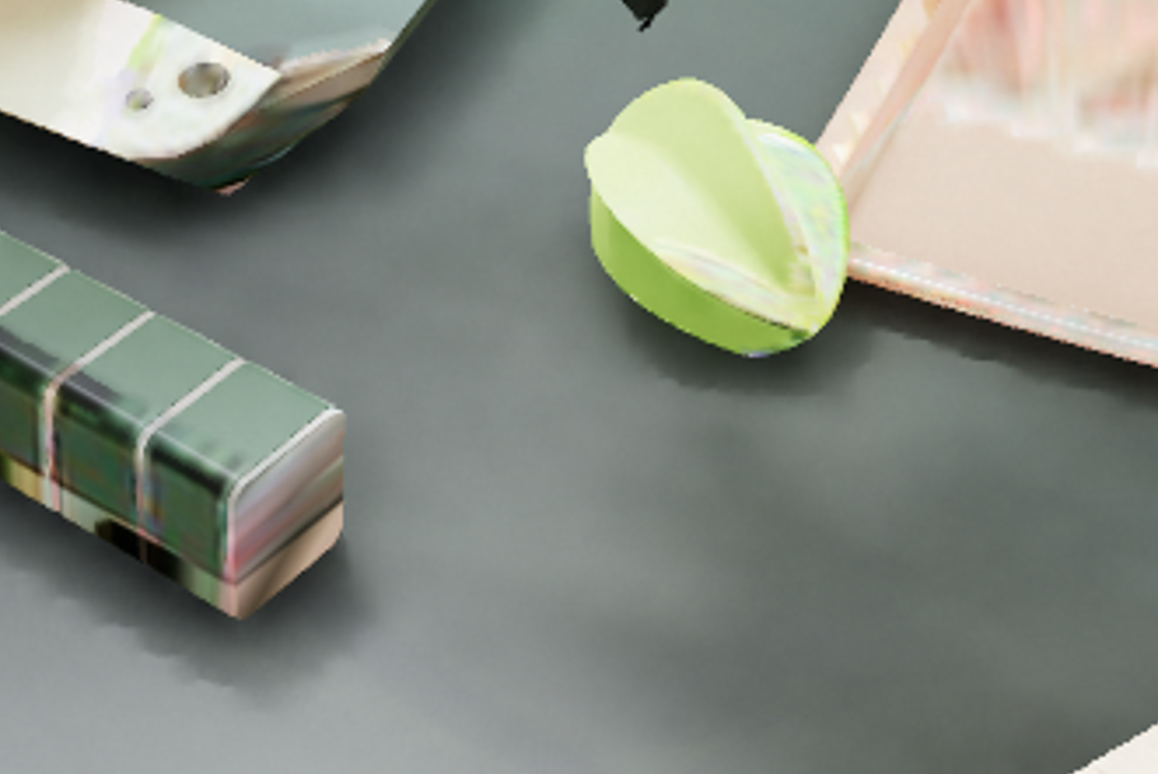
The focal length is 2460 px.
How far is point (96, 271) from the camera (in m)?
0.580
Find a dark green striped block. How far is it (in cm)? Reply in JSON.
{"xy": [232, 464], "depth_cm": 47.2}
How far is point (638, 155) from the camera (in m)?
0.559
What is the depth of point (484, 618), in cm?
49.1
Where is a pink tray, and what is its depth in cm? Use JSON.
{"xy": [1058, 138], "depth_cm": 61.0}
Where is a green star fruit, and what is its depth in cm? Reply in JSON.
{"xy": [680, 232], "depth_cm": 54.1}
